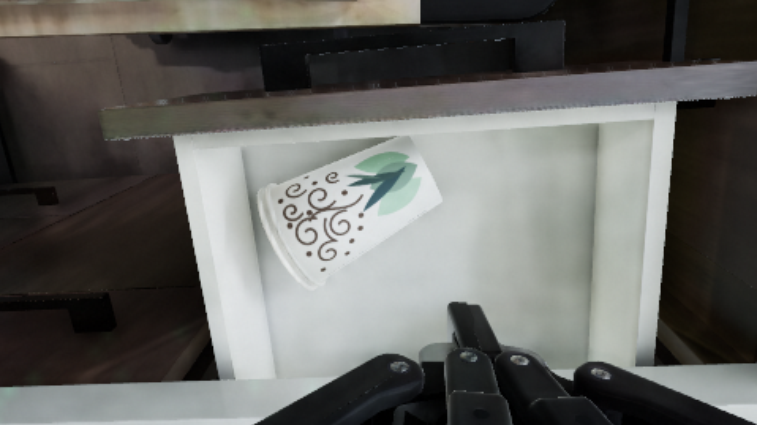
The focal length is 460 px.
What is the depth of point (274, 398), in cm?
29.9
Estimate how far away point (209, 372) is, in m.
0.384
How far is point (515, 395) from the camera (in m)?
0.104
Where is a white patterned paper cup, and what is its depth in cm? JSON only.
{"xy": [351, 214], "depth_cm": 32.4}
